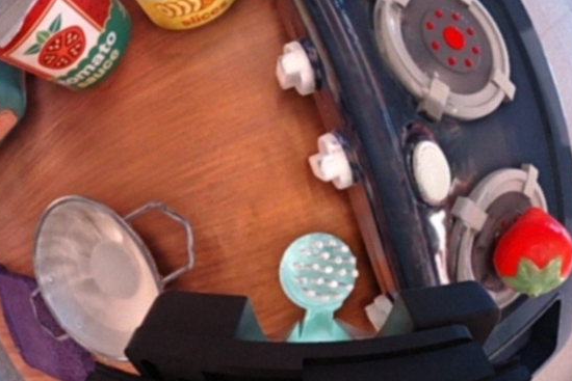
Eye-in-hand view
Prompt: Along the line the hand is pointing, how far ahead of the fingertips does the tomato sauce can near <91, 31> lie?
Response: ~0.8 centimetres

Prompt: Which way is the tomato sauce can near <91, 31> from the fingertips, left or right, and how far?
Response: left by 11.2 centimetres

Prompt: From the camera's perspective on the wrist, up or down to point at the tomato sauce can near <91, 31>?
Response: up

